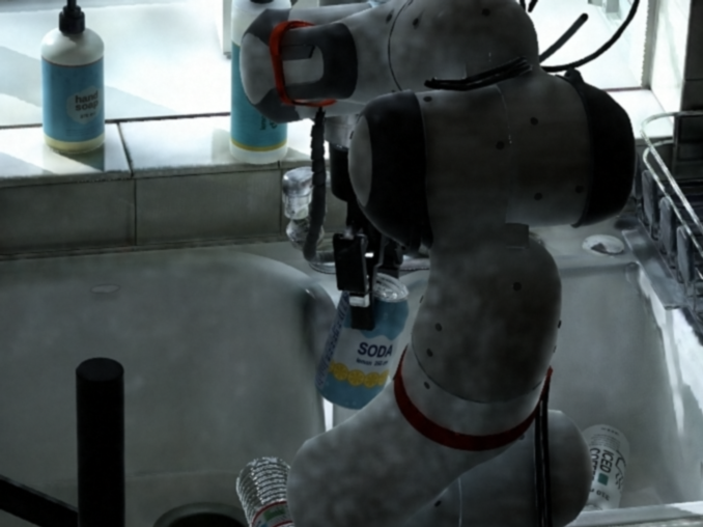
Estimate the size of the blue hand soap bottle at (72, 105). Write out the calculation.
Physical size ≈ 12.8 cm
Opposite edges: (72, 34), (73, 153)
Apparent size = √((73 - 72)² + (153 - 34)²) = 119 px
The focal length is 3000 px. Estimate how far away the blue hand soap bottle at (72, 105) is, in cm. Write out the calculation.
Depth = focal length · physical size / apparent size = 3000 · 12.8 / 119 = 322.7 cm
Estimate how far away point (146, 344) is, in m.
3.172
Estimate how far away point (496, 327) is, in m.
2.217
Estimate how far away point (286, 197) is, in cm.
291.2
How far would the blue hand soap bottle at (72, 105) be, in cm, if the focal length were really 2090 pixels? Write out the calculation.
Depth = focal length · physical size / apparent size = 2090 · 12.8 / 119 = 224.8 cm
